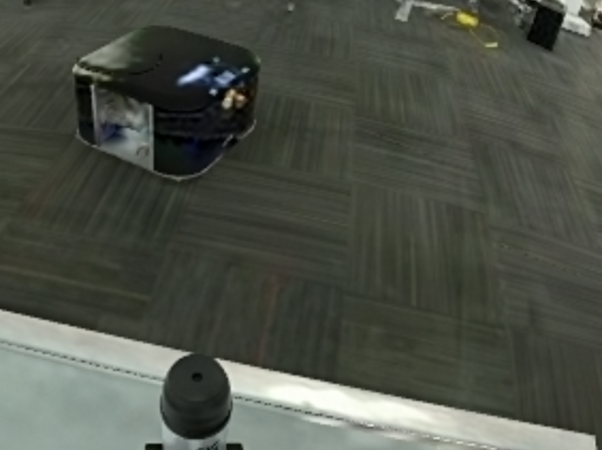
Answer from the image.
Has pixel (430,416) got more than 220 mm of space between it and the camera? Yes.
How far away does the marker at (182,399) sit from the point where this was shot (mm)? 103 mm.
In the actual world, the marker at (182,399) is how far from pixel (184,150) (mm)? 2031 mm.
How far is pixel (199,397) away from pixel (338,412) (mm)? 275 mm.
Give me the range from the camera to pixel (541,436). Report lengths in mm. 375 mm.
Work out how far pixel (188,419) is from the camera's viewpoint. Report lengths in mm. 105 mm.
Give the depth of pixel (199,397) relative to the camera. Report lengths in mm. 103 mm.
